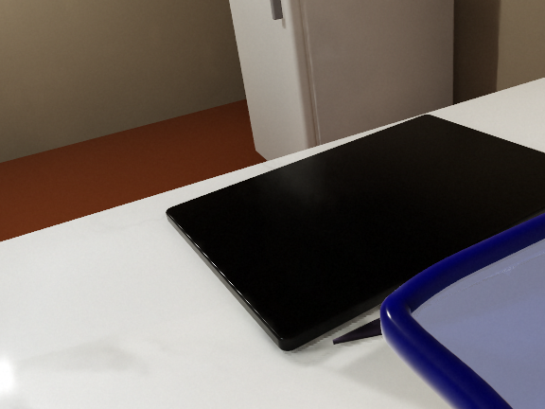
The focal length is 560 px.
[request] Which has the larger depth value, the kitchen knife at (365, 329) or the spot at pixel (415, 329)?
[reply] the kitchen knife at (365, 329)
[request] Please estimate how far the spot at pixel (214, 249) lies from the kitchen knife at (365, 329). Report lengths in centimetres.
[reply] 15.3 cm
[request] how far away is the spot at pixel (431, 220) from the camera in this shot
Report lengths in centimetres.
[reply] 44.5 cm
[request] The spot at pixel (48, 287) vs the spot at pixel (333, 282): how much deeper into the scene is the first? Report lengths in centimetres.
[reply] 7.1 cm
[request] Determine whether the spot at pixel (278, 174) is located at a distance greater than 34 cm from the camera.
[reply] yes
